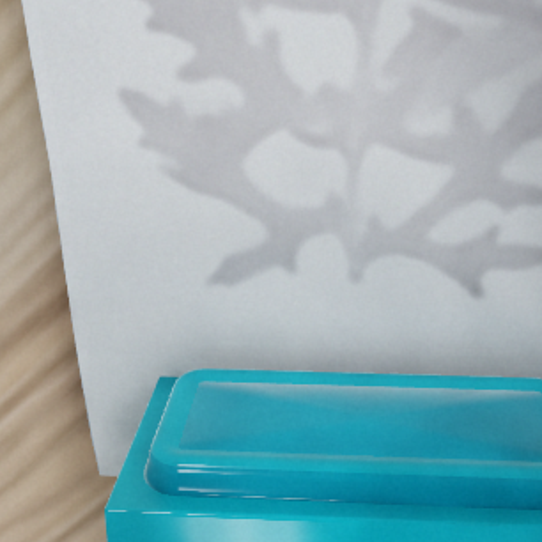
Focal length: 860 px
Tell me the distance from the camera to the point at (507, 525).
About 0.101 m from the camera.
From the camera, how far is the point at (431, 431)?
Its depth is about 0.113 m.
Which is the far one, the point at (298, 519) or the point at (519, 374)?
My answer is the point at (519, 374).
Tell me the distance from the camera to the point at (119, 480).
Somewhere near 0.110 m.
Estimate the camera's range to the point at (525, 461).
Depth: 0.106 m.
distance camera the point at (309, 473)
The point at (309, 473) sits about 0.106 m away.
